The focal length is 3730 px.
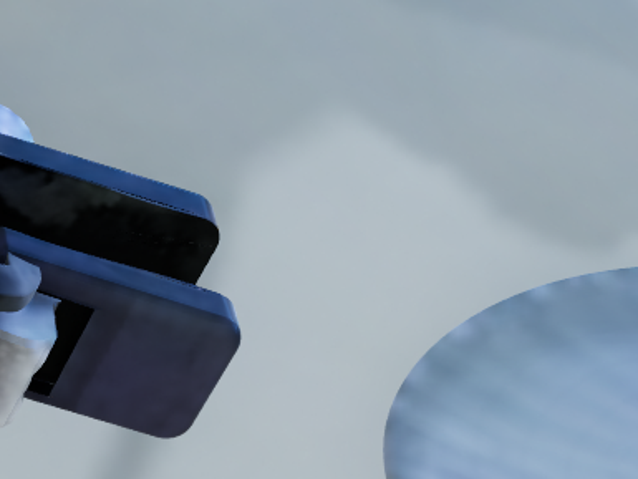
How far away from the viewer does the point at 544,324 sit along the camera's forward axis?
0.57m

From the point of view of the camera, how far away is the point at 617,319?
0.58 metres

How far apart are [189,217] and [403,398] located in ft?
0.17

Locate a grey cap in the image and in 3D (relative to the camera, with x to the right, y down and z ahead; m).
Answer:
(599, 416), at (0.042, 0.026, 0.554)

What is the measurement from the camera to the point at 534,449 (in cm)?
54.3

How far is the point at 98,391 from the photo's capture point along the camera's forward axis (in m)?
0.51

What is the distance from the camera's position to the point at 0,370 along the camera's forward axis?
1.588ft

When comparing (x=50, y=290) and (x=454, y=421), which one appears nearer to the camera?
(x=50, y=290)

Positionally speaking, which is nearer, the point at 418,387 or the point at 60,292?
the point at 60,292

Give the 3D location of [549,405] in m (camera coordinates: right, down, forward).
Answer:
(0.034, 0.025, 0.555)

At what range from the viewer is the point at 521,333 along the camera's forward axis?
0.57m

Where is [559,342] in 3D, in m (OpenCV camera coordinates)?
(0.037, 0.016, 0.571)

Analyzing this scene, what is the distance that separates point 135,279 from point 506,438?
73 mm

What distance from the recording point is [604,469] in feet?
1.77

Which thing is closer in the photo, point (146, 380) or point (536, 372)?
point (146, 380)

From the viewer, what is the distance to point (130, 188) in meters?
0.52

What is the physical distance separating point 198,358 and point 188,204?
2.7 cm
